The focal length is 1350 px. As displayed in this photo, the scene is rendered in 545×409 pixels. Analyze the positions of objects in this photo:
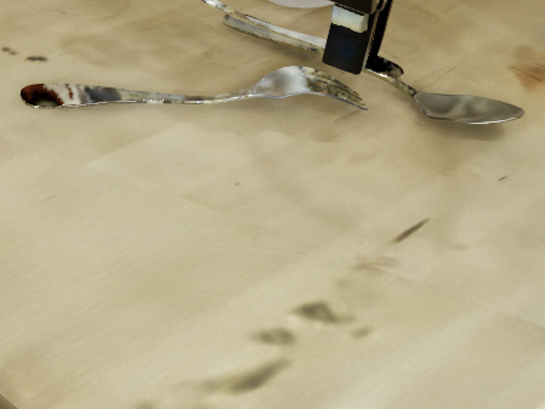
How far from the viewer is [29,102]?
0.709 metres

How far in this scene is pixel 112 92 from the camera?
72.9cm

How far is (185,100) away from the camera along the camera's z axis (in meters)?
0.741

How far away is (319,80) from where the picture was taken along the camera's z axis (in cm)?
76.2

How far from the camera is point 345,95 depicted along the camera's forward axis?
0.766m

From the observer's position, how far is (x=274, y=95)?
0.747 m

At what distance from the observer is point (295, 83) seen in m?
0.752

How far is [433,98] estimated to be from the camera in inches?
31.28
